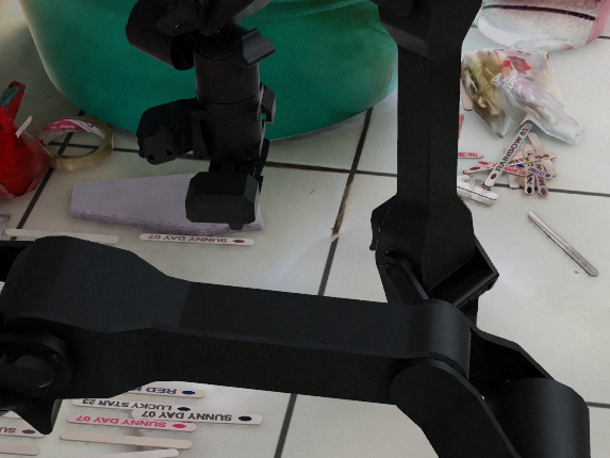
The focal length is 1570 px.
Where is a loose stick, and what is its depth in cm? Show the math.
Position in the image: (230, 243)
Endpoints: (139, 237), (254, 242)
Apparent size = sqrt((254 - 139)^2 + (242 - 237)^2) = 115 px
True size: about 11.3 cm
Distance = focal length * true size / apparent size = 1570 * 11.3 / 115 = 154.3 cm
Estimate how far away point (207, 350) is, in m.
0.75
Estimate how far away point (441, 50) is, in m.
1.18
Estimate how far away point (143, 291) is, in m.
0.76
